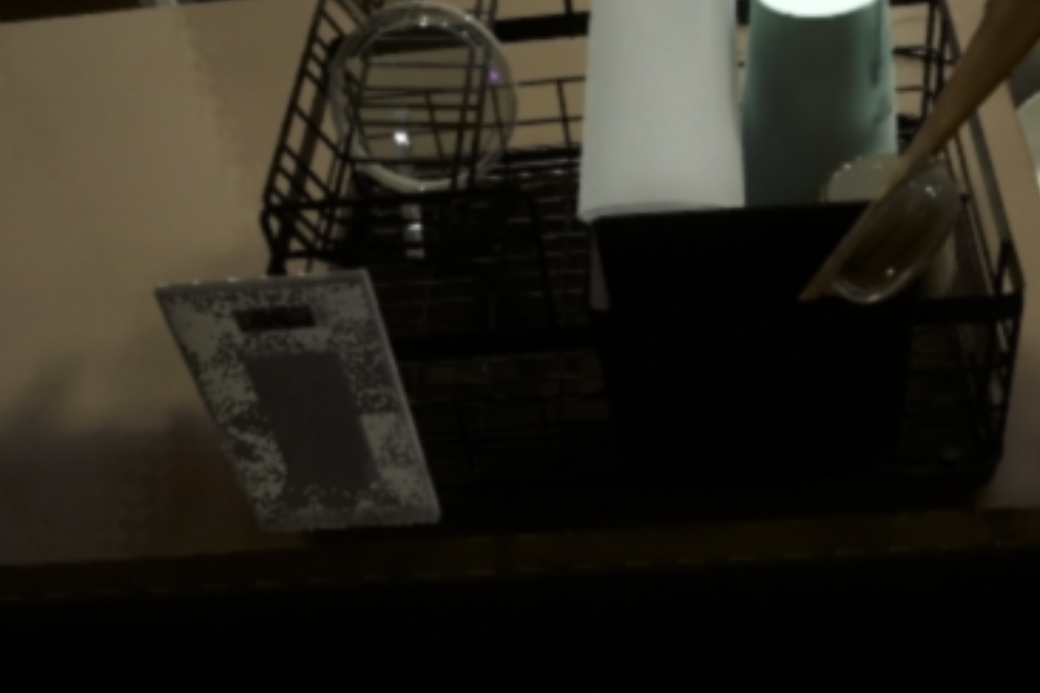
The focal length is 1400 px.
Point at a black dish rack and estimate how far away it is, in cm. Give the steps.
Pixel: (723, 364)
Opposite edges: (264, 233), (1014, 374)
Span in pixels = √((1014 - 264)² + (374 - 233)²) = 763 px
True span ≈ 37.3 cm
Depth = focal length · true span / span in pixels = 1400 · 37.3 / 763 = 68.4 cm
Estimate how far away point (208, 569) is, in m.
0.572
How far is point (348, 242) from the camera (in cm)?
59.9
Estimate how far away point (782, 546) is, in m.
0.540
